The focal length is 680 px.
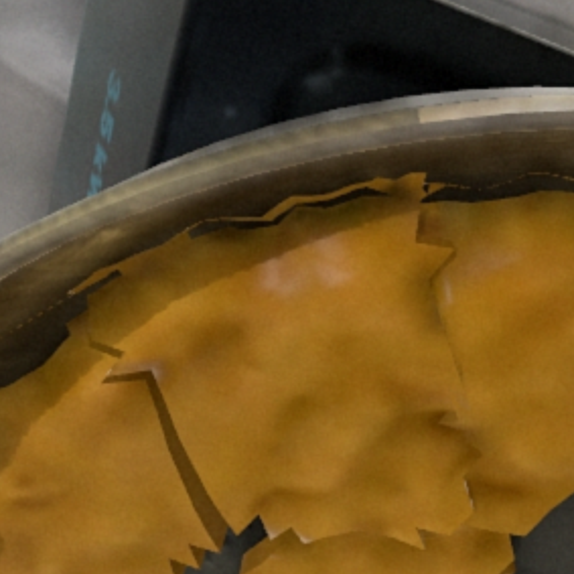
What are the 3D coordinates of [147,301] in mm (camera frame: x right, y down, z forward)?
(-23, 2, 115)

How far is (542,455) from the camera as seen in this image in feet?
0.389

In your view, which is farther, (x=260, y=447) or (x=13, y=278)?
(x=260, y=447)

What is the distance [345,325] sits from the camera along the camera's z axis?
11.1 cm

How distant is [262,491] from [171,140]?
73 millimetres

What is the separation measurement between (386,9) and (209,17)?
0.112 ft

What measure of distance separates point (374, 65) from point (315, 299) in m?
0.054

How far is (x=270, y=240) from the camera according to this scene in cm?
11.3

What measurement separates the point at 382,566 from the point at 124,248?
0.084 m

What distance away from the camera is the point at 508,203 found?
0.109 meters

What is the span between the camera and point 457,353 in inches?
4.44

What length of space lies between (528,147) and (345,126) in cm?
4.2

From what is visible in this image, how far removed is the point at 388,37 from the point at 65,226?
0.282 feet

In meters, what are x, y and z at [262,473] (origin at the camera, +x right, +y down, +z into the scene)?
(-0.004, 0.034, 0.127)

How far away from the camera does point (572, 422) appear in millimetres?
116

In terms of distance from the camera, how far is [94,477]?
131mm

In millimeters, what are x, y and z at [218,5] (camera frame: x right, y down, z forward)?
(-13, -54, 133)

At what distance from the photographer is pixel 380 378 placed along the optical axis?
117 millimetres

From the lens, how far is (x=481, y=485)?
0.129 m
